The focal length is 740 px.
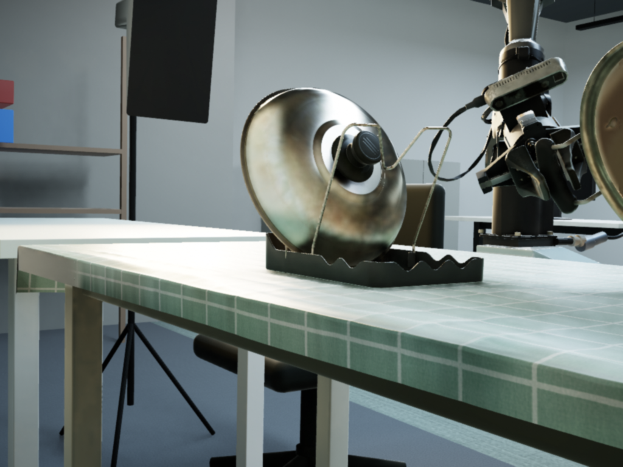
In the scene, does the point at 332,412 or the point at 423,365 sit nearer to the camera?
the point at 423,365

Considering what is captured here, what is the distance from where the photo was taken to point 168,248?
43.17 inches

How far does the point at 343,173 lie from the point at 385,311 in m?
0.28

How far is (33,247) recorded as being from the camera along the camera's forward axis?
41.65 inches

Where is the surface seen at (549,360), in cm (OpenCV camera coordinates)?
(11.5, 6.1, 35.7)

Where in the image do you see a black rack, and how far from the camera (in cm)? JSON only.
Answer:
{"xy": [401, 270], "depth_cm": 64.7}

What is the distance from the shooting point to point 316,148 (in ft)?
2.46

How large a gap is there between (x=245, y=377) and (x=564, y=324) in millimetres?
1197

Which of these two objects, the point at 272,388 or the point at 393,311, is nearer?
the point at 393,311

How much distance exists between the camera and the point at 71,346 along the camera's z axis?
3.501 feet

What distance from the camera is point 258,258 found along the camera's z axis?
0.94 metres

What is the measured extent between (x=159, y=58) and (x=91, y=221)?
1.765 ft

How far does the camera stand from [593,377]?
1.080 ft

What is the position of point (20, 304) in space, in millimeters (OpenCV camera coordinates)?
(-518, 126, 1315)

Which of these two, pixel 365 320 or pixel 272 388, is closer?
pixel 365 320

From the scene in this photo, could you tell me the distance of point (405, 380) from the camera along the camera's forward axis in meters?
0.43

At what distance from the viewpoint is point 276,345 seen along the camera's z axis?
53.7 cm

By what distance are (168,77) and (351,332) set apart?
5.765ft
